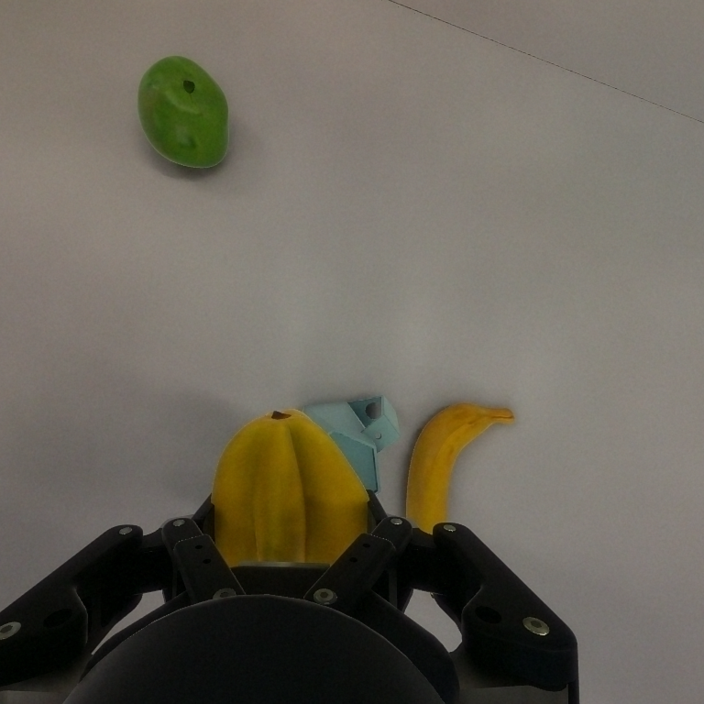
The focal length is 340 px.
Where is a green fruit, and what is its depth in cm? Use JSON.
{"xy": [195, 137], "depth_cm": 29.8}
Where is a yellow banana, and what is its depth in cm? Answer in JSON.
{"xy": [452, 426], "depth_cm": 32.1}
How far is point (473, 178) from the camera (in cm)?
35.8
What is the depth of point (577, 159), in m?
0.361
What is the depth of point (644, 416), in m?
0.354
